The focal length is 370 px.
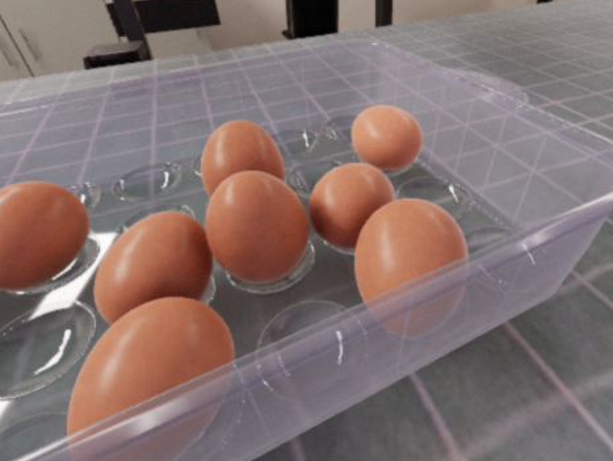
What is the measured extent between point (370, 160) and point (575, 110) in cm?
20.7

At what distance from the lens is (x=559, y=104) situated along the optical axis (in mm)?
296

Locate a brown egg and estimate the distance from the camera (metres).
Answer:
(13,219), 0.171 metres

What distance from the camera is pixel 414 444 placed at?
12.6 cm

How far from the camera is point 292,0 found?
0.525m

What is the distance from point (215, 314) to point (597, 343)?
0.147m

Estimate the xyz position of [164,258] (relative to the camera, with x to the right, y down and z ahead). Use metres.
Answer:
(-0.051, 0.009, 0.146)

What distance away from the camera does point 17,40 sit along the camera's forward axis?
5.632ft

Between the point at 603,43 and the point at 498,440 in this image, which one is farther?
the point at 603,43

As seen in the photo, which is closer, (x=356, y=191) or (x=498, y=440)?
(x=498, y=440)

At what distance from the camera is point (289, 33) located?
23.26 inches

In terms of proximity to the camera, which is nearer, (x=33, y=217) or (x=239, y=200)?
(x=239, y=200)

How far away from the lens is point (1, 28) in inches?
66.08

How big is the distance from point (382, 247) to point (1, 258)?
15.4cm

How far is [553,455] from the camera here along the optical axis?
117 mm

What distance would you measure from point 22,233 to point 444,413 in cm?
18.1

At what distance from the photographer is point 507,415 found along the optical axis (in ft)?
0.418

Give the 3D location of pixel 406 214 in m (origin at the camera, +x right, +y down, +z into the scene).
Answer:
(0.037, -0.006, 0.131)
